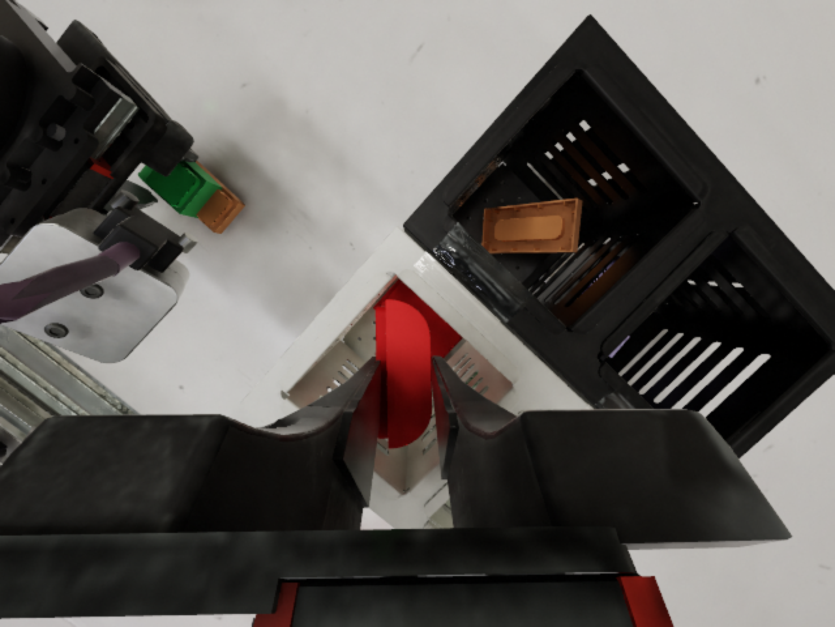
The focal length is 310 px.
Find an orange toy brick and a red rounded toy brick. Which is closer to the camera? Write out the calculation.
Orange toy brick: at (223, 200), depth ≈ 24.0 cm
Red rounded toy brick: at (410, 371), depth ≈ 13.4 cm
Comparison: 13.4 < 24.0
Answer: red rounded toy brick
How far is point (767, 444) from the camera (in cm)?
29.0
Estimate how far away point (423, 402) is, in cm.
13.4
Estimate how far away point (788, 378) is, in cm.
14.6
